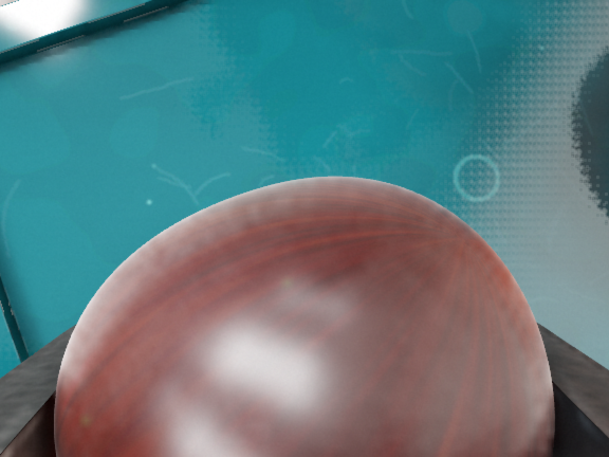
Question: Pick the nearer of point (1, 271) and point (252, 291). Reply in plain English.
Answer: Looks like point (252, 291).

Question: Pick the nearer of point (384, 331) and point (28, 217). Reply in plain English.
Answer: Looks like point (384, 331).

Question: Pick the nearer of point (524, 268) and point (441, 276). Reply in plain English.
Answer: Looks like point (441, 276).

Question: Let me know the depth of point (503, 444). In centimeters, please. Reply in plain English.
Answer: Estimated at 9cm.

